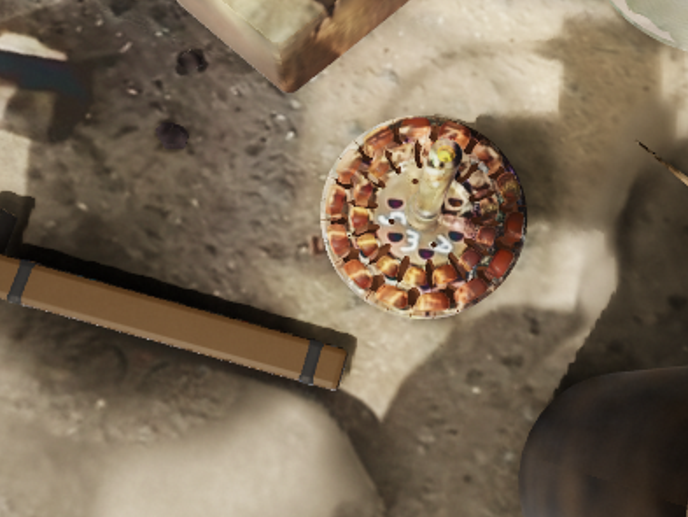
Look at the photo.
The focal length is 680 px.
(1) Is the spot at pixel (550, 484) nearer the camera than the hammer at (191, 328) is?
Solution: Yep.
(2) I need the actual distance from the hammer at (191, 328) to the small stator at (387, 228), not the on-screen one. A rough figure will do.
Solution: 14 cm.
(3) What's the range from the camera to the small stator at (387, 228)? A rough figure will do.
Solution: 43 cm.
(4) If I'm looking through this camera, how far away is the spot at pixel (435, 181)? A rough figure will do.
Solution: 35 cm.
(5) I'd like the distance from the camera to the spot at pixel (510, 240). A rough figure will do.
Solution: 43 cm.
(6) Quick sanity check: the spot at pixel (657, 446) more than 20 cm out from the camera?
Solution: Yep.
